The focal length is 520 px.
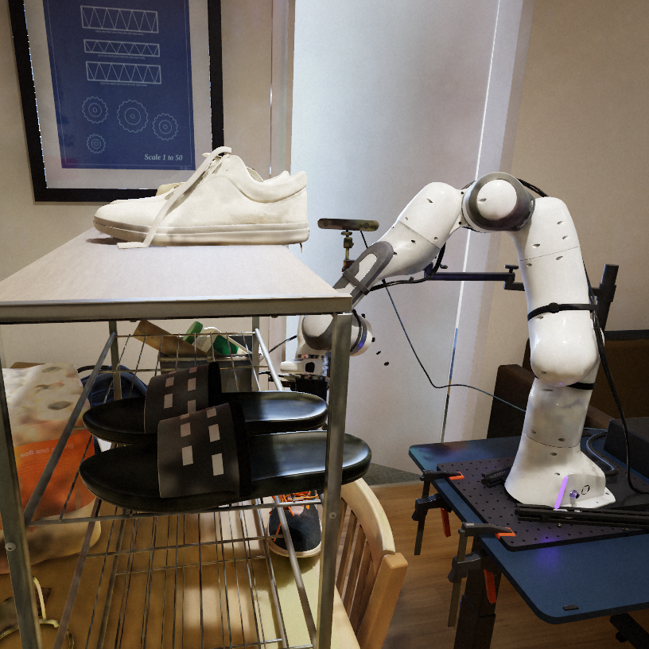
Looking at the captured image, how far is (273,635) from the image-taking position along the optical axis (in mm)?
835

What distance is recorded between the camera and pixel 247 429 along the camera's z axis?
612mm

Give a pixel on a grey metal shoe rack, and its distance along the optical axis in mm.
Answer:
(91, 262), 564 mm

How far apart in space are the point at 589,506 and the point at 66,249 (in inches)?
43.32

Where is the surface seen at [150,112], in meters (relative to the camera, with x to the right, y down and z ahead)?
(-0.586, -0.711, 1.743)

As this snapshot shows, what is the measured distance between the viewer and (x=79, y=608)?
85.6 centimetres

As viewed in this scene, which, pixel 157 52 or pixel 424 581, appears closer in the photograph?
pixel 157 52

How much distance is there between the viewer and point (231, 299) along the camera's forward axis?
1.352 ft

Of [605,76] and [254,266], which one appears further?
[605,76]

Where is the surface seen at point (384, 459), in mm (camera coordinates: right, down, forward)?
(318, 724, 2783)

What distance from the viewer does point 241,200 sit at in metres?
0.713

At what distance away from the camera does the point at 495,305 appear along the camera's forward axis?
7.638 ft

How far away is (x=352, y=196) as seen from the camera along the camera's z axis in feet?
8.253

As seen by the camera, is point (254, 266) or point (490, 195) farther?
point (490, 195)

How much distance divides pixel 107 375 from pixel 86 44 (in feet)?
3.488

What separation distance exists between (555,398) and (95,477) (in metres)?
0.900

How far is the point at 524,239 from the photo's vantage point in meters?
1.031

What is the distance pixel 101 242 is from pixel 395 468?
7.673 ft
